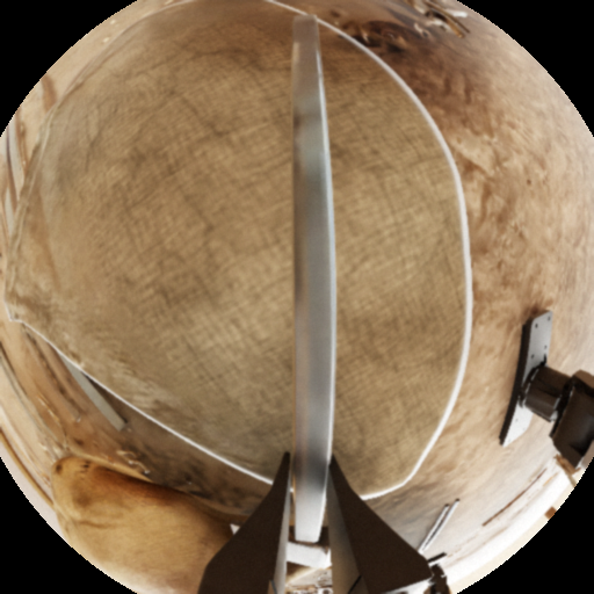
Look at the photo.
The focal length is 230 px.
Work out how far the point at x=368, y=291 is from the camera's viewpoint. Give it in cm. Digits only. 15.6
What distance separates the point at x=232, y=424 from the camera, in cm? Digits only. 16.4
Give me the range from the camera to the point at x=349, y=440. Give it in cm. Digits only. 17.0
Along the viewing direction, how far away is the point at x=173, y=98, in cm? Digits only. 12.1
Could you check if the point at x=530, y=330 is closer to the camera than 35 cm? Yes.
